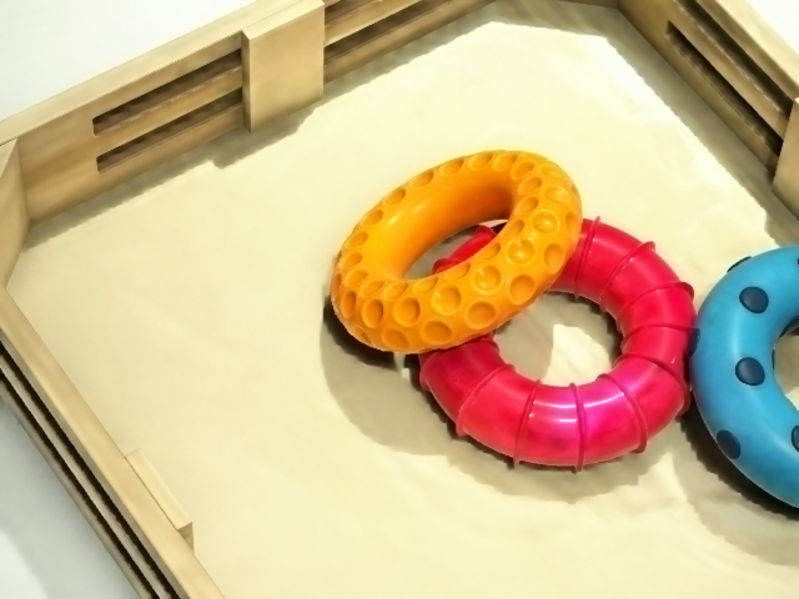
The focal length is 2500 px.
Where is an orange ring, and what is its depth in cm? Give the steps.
Location: (388, 308)
Edges: (343, 323), (571, 179)
Span in pixels = sqrt((571 - 343)^2 + (323 - 179)^2) = 270 px
Real span: about 8.8 cm
Distance from the camera = focal length * real span / span in pixels = 2500 * 8.8 / 270 = 81.5 cm
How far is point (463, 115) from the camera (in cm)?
89.8
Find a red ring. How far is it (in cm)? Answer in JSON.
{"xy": [651, 330], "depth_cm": 81.5}
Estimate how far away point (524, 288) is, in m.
0.789
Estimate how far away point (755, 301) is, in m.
0.802
